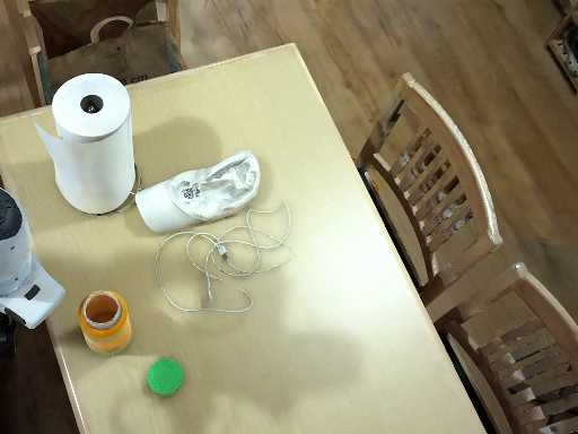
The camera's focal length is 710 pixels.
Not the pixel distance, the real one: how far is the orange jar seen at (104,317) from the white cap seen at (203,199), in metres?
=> approximately 0.32 metres
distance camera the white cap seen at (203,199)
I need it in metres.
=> approximately 1.53 metres
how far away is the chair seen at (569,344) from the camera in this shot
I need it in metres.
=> approximately 1.50 metres
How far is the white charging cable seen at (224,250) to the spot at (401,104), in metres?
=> approximately 0.57 metres
